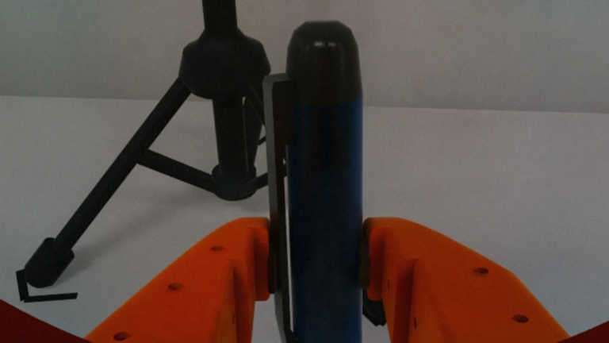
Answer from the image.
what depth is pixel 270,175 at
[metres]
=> It's 0.088 metres away.
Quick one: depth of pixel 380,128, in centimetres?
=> About 42.7 centimetres from the camera.
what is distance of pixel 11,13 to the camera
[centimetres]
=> About 43.7 centimetres from the camera.
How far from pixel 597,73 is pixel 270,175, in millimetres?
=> approx 393 millimetres
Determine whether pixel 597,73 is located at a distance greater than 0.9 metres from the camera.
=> No.
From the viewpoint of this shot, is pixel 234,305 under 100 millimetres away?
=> Yes.
